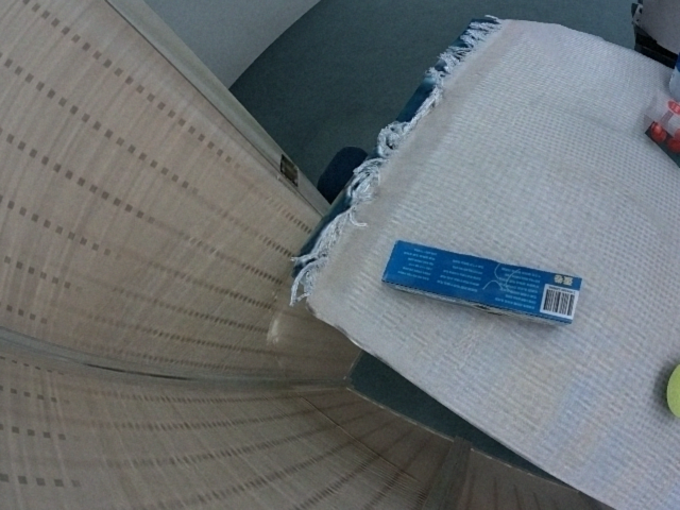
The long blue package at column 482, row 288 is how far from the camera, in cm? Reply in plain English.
That's 26.2 cm.
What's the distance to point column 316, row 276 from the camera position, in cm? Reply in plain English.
Approximately 41.6 cm.
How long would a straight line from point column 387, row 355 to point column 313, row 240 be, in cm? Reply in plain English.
roughly 20.5 cm
